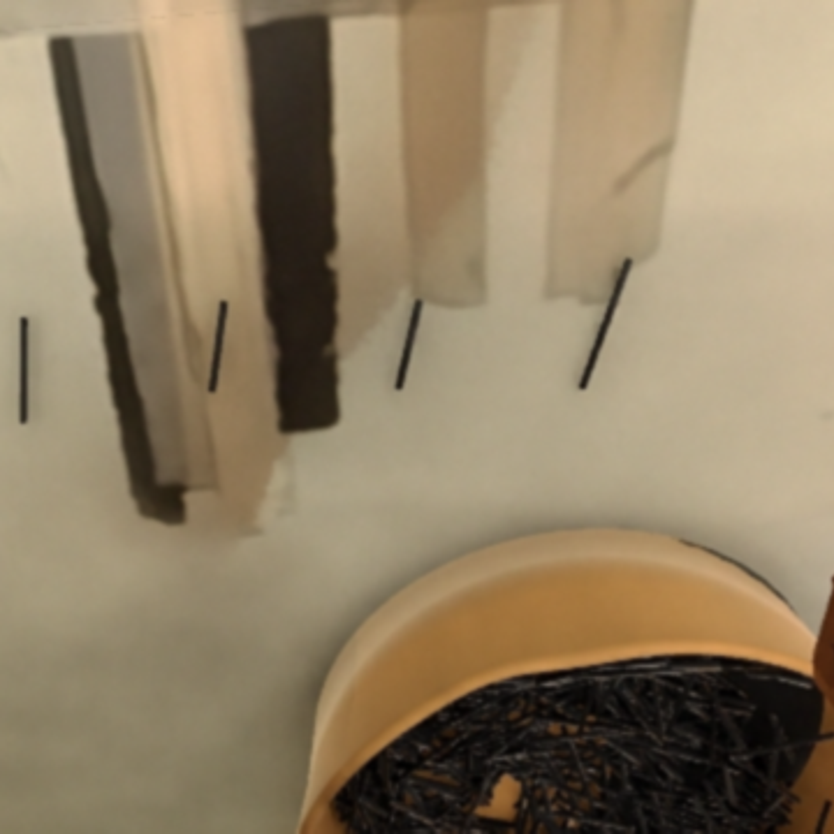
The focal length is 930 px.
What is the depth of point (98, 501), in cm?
20.9
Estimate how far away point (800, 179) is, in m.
0.177
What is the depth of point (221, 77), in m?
0.166
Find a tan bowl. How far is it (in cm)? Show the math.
Location: (397, 663)
Edge pixels: (315, 724), (752, 576)
Size in pixels = √((752 - 315)² + (724 - 576)²) = 461 px
Actual size ≈ 10.5 cm
Depth = focal length · actual size / size in pixels = 930 · 10.5 / 461 = 21.2 cm
